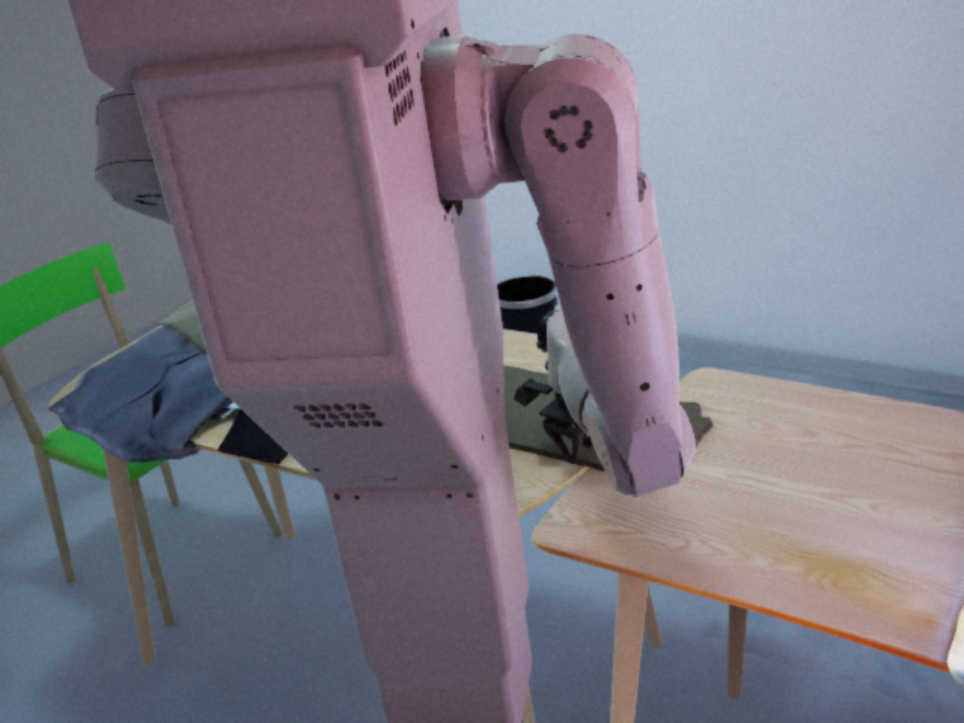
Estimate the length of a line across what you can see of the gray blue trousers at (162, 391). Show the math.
Physical span ~ 26.9 cm
Edge pixels: (103, 448), (203, 353)
Span in the image = sqrt((203 - 103)**2 + (448 - 353)**2) = 138 px
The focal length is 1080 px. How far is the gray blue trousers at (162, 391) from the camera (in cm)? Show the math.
Distance = focal length * physical span / span in the image = 1080 * 26.9 / 138 = 210.5 cm
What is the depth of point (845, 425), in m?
1.74
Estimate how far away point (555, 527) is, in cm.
161.4
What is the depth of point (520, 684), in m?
1.36
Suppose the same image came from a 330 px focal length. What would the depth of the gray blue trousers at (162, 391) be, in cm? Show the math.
Distance = focal length * physical span / span in the image = 330 * 26.9 / 138 = 64.3 cm
